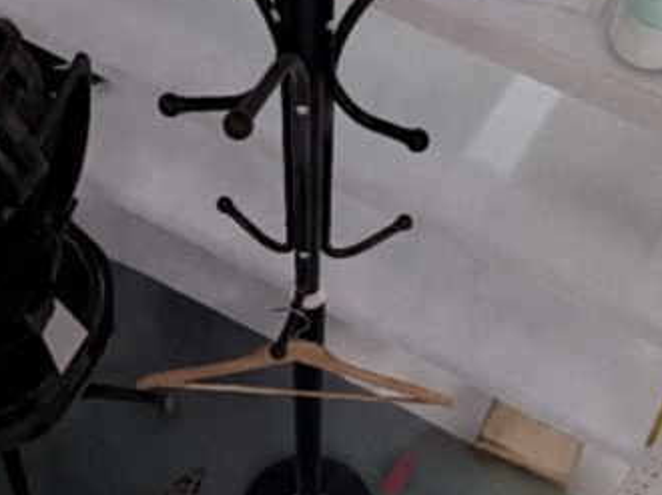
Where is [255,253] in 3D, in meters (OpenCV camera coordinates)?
(-0.165, 0.017, 2.061)

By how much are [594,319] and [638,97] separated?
0.872 m

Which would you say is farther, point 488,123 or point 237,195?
point 237,195

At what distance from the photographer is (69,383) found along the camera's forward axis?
1714 mm

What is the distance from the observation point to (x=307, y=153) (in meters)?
0.946

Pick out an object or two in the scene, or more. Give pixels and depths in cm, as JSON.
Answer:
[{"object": "light brown clothes hanger", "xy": [336, 365], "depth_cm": 121.9}]

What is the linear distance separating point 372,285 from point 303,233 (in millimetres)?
967

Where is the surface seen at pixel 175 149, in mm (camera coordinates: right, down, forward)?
(-361, -224, 2218)

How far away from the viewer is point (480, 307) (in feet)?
6.485

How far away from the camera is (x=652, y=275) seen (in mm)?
1529

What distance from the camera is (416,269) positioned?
2031 millimetres

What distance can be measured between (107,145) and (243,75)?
584 mm

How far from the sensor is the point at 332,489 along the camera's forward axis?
2043 mm

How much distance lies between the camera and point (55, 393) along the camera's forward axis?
1.684 m

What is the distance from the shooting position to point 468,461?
2.120 m

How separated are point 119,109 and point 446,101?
89.9cm
